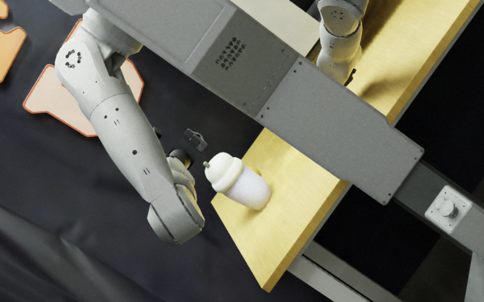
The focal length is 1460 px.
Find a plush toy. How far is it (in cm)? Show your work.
Pixel: (253, 187)
Endpoints: (203, 162), (270, 197)
Size in the image = √((270 - 203)² + (197 - 162)²) = 76 px
Physical size ≈ 21.0 cm
Depth = focal length · physical size / size in the image = 1460 · 21.0 / 76 = 403.4 cm
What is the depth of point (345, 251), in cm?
468.5
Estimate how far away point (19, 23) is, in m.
4.348
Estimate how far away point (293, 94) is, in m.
3.373
